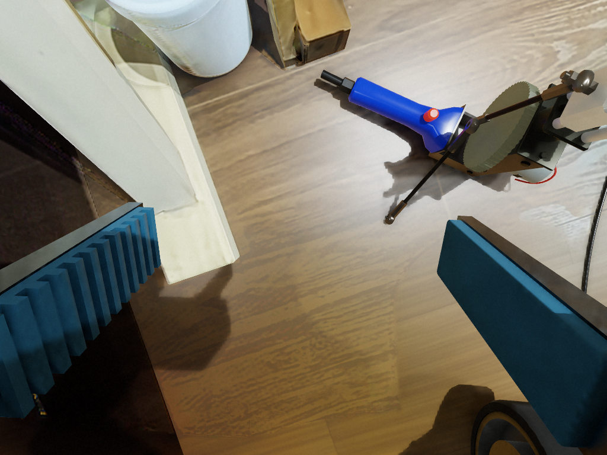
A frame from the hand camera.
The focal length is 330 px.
Estimate depth: the black cable @ (590, 247).
~41.6cm

For this image, determine the depth of the tufting gun @ (504, 134).
~29.2cm

Tell me how far into the scene point (111, 53) sits, measured from the camera.
~36.1cm

Point (137, 221) or point (513, 454), farther from camera?
point (513, 454)

Between point (111, 53) and the tufting gun @ (504, 134), what's the distance?
~40.4cm

Say which is nearer to the lens: point (144, 63) or point (514, 256).
point (514, 256)

Please estimate how far the black cable @ (590, 247) lies from point (144, 63).
~57.0cm

